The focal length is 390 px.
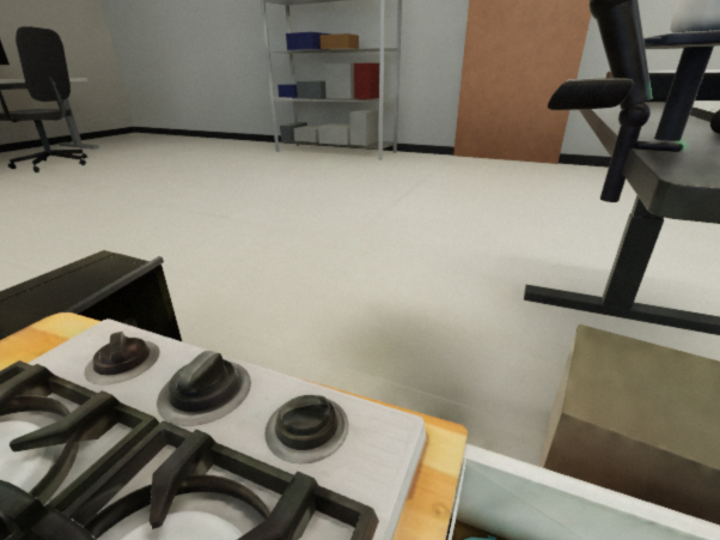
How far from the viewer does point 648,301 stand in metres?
1.476

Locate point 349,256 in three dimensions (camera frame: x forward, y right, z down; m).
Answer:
(1.829, -0.048, -0.060)

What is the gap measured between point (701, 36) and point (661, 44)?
29 millimetres

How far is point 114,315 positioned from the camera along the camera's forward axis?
957mm

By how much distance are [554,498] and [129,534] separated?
0.756 ft

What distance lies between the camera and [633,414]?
2.131 feet

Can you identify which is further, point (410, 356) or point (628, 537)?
point (410, 356)

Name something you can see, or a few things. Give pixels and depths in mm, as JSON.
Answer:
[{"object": "stove knob", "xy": [301, 422], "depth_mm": 226}]

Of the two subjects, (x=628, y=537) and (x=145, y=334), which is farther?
(x=145, y=334)

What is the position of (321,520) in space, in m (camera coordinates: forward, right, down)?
(0.189, -0.019, 0.122)

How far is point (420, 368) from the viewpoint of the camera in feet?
3.762

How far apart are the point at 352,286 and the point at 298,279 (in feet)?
0.769

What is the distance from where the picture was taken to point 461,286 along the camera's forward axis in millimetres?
1576

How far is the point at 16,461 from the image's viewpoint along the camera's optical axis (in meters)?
0.209

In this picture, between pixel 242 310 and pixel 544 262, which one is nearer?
pixel 242 310

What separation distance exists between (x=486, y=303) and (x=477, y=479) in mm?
1272

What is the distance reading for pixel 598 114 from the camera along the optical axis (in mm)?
668

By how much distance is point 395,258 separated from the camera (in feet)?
5.959
